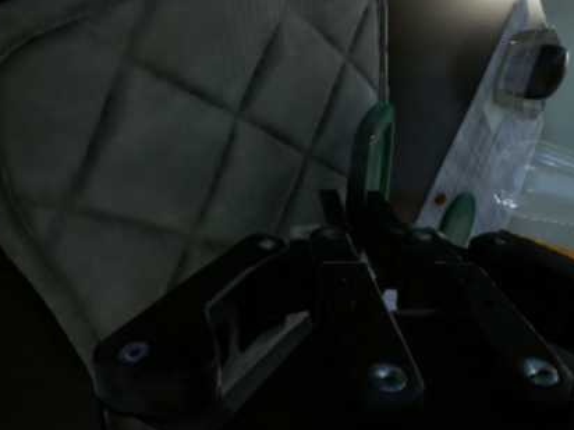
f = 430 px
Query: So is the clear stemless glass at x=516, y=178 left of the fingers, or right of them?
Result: Right
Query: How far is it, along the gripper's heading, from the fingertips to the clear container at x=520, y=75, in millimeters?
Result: 251 mm
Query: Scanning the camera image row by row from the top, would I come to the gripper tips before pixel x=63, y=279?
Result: Yes
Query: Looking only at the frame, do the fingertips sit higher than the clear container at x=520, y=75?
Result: No
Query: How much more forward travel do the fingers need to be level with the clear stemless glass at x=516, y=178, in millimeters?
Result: 268 mm
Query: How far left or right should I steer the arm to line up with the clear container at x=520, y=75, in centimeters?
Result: 20.9 cm to the right
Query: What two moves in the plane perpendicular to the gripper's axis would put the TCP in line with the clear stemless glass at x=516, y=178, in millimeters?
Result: 234 mm to the right, 86 mm down
